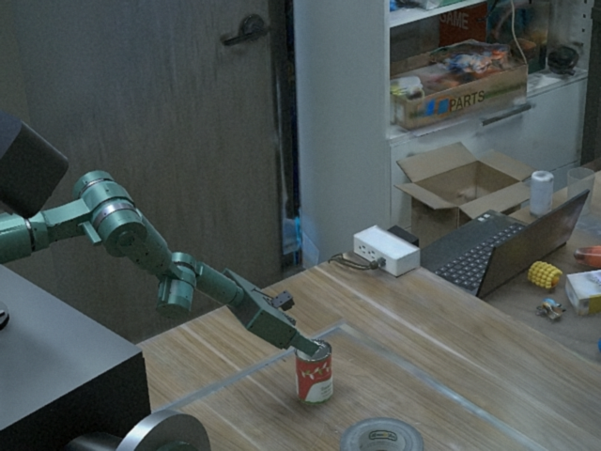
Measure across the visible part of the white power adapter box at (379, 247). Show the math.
Actual size ≈ 15.7 cm
Opposite edges: (354, 234), (416, 267)
Size in the image = √((416 − 354)² + (267 − 234)²) = 70 px
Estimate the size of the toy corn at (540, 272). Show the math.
Actual size ≈ 6.7 cm
Opposite edges: (530, 268), (558, 281)
Size in the image = √((558 − 530)² + (281 − 268)²) = 31 px
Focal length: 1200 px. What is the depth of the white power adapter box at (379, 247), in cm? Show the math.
Depth = focal length × actual size ÷ size in the image = 1200 × 15.7 ÷ 70 = 269.1 cm
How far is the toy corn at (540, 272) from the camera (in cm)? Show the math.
Depth = focal length × actual size ÷ size in the image = 1200 × 6.7 ÷ 31 = 259.4 cm
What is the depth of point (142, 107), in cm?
351.6
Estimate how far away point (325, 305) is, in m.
2.453
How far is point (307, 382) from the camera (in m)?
2.140
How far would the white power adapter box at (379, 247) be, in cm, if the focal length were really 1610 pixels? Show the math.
Depth = focal length × actual size ÷ size in the image = 1610 × 15.7 ÷ 70 = 361.1 cm
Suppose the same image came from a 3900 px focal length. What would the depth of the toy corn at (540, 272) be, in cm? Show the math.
Depth = focal length × actual size ÷ size in the image = 3900 × 6.7 ÷ 31 = 842.9 cm
